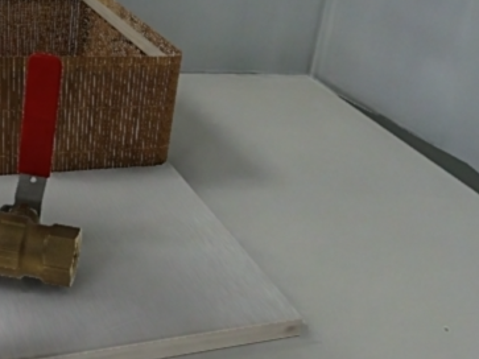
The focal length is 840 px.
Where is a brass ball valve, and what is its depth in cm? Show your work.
Location: (41, 255)
Endpoints: (3, 277), (38, 53)
Size in the image = sqrt((38 - 3)^2 + (277 - 53)^2) = 227 px
Actual size: about 10.6 cm
Depth = focal length * actual size / size in the image = 840 * 10.6 / 227 = 39.2 cm
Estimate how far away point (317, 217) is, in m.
0.509
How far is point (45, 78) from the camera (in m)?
0.392
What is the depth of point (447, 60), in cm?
60.5
